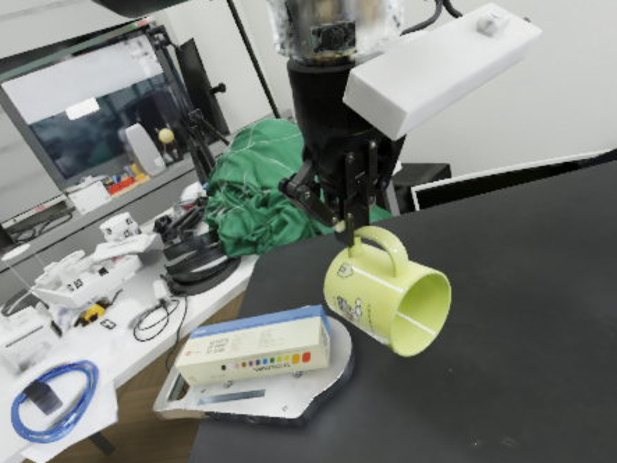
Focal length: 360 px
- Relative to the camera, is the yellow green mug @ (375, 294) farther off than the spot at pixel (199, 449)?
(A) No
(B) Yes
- A
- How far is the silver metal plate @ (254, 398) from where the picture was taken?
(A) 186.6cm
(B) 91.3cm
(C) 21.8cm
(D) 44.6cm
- D
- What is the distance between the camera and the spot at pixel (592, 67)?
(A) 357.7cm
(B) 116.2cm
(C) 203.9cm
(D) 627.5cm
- B
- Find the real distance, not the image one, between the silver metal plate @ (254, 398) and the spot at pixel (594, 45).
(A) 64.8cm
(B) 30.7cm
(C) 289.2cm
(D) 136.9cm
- D
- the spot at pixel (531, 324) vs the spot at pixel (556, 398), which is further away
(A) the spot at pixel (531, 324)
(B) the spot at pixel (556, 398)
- A
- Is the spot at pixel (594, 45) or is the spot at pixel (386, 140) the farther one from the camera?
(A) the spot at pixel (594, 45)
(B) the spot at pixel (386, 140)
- A
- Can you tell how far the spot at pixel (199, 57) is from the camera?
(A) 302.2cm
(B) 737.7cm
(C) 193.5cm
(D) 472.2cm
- C
